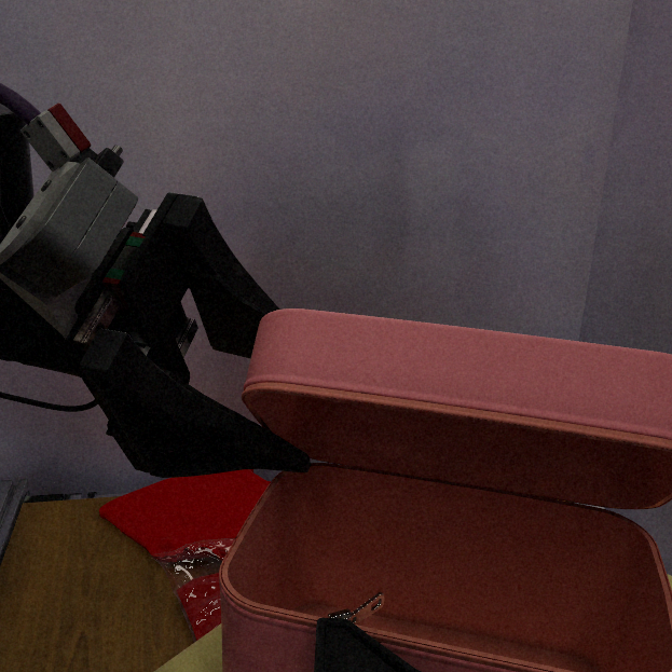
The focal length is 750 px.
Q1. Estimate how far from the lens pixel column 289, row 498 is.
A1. It's about 41.7 cm away.

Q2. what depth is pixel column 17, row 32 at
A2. 80.9 cm, roughly.

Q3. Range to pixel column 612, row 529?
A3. Depth: 38.6 cm.

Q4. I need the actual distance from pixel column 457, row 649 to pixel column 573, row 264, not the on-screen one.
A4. The distance is about 79.7 cm.

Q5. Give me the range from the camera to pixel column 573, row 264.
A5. Depth: 101.1 cm.

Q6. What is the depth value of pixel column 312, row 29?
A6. Estimated at 85.2 cm.

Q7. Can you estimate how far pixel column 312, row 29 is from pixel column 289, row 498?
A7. The distance is about 61.7 cm.

